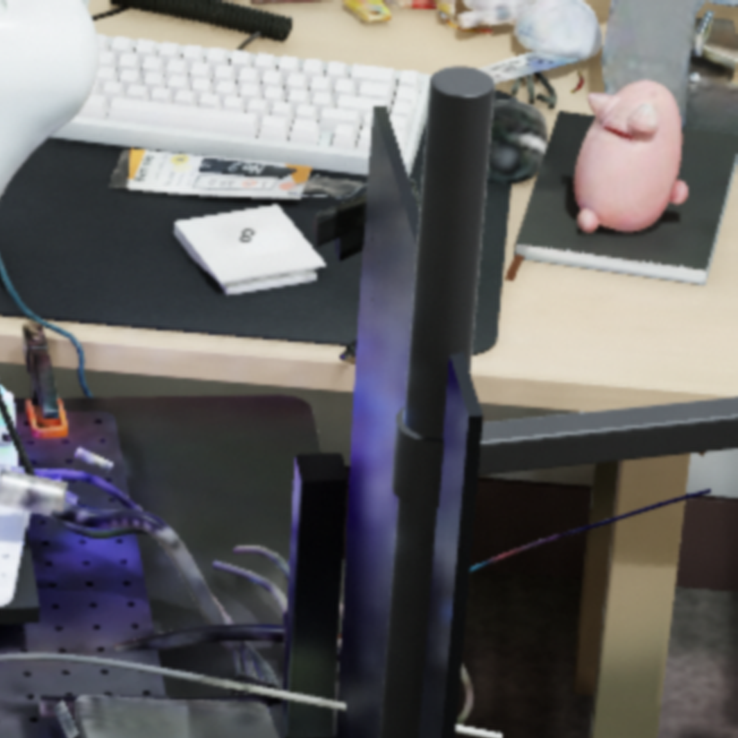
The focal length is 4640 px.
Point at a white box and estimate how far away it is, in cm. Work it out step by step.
Position in the image: (241, 254)
Endpoints: (195, 259), (307, 240)
Span in pixels = sqrt((307 - 195)^2 + (259 - 240)^2) = 114 px
Real span: about 8.8 cm
Depth = focal length * real span / span in pixels = 4640 * 8.8 / 114 = 358.2 cm
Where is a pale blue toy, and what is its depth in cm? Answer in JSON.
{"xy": [567, 35], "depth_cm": 371.2}
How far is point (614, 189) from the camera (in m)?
3.461
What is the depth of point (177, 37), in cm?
377.1
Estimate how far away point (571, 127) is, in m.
3.628
